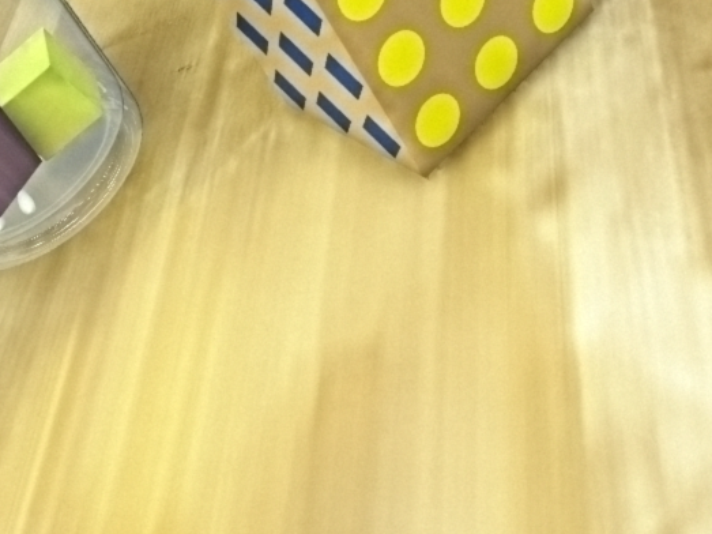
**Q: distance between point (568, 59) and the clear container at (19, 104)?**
Somewhere around 156 mm.

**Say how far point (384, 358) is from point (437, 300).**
19 mm

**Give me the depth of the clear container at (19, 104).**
Its depth is about 376 mm.

